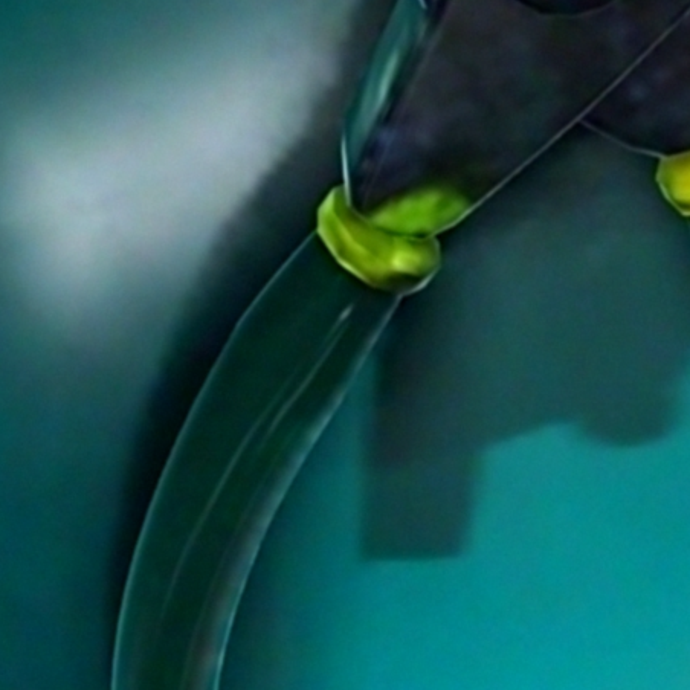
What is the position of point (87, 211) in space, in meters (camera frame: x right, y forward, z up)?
(-0.018, 0.116, 0.009)

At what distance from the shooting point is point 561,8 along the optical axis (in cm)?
9.6

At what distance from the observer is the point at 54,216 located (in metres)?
0.116

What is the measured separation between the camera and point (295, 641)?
15.1cm

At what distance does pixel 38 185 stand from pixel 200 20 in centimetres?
1.7

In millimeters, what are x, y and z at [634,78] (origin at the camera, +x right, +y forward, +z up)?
(17, 102, 16)

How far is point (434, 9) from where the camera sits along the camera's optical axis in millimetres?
97

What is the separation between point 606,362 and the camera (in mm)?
129

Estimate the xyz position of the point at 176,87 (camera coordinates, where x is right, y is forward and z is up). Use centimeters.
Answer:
(-1.1, 11.0, 1.7)

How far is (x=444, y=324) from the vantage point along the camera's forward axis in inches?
4.93

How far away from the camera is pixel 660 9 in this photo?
0.321ft

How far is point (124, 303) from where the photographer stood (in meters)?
0.122

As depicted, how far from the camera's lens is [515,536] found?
142 millimetres
